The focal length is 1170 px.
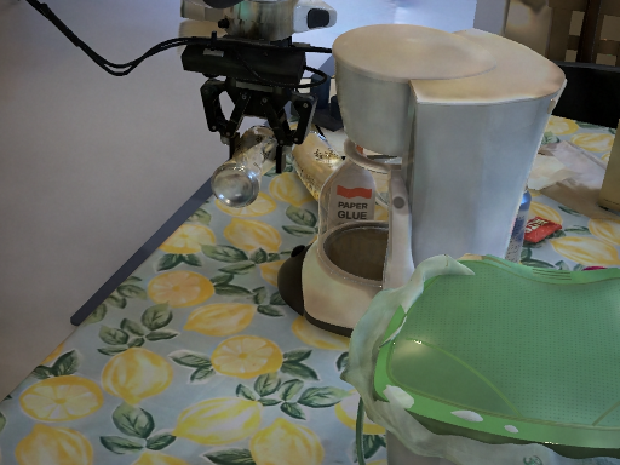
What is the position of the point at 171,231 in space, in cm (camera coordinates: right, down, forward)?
(-34.4, -0.2, 289.9)

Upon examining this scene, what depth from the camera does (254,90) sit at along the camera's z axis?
4.537 feet

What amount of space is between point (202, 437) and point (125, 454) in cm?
7.7

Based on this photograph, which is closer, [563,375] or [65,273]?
[563,375]

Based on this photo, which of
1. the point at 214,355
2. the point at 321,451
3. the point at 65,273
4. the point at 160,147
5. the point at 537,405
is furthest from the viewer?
the point at 160,147

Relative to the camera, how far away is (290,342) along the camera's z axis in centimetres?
127.1

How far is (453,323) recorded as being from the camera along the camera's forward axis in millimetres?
915

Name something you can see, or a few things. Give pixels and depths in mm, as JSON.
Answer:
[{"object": "white coffee maker", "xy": [478, 155], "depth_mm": 1145}, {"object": "bin liner bag", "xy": [372, 333], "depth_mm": 944}]

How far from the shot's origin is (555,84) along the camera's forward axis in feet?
3.802

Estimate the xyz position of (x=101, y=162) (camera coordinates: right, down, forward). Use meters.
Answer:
(-0.576, -0.192, 3.219)

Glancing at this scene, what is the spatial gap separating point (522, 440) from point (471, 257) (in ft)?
0.680

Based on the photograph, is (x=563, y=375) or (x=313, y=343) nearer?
(x=563, y=375)

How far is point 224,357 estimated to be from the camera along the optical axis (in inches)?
48.75

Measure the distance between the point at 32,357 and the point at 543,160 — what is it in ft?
4.067

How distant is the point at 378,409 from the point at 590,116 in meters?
1.150

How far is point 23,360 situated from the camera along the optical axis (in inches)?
95.84

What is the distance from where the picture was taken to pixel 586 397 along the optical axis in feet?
2.802

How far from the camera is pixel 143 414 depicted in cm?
114.8
